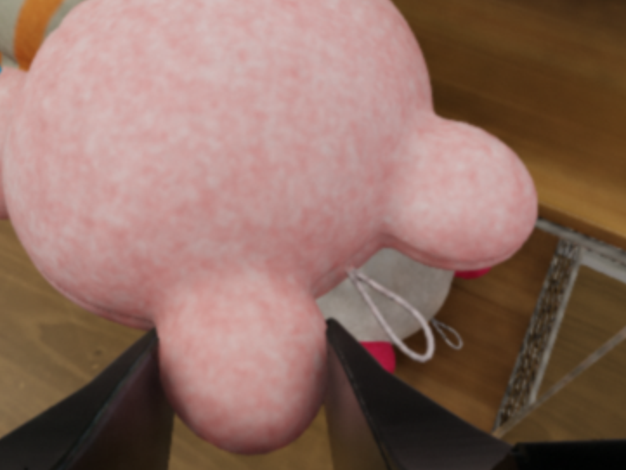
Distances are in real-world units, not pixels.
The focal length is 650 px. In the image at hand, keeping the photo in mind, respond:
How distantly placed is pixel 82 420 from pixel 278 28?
3.27 inches

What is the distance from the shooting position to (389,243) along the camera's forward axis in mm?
152

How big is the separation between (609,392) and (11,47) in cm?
43.4

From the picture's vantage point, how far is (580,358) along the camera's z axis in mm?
470

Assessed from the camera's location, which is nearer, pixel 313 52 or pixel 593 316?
pixel 313 52

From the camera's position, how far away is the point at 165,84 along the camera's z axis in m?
0.125

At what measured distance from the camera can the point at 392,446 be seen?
0.077 meters

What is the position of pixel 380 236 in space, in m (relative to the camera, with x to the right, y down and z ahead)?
(0.016, 0.000, 0.151)

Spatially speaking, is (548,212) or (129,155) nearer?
(129,155)

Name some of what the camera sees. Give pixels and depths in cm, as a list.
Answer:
- pink stuffed toy (108, 108): 12.6 cm

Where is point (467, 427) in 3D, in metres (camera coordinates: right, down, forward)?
(0.019, 0.024, 0.083)

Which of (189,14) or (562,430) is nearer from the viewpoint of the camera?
(189,14)

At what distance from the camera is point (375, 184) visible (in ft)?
0.461

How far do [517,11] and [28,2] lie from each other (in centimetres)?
19.3

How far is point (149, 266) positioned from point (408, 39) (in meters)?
0.080

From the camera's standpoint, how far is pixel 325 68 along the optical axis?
132mm

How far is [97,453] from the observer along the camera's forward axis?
0.298 feet

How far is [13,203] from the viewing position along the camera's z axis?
14.2 cm
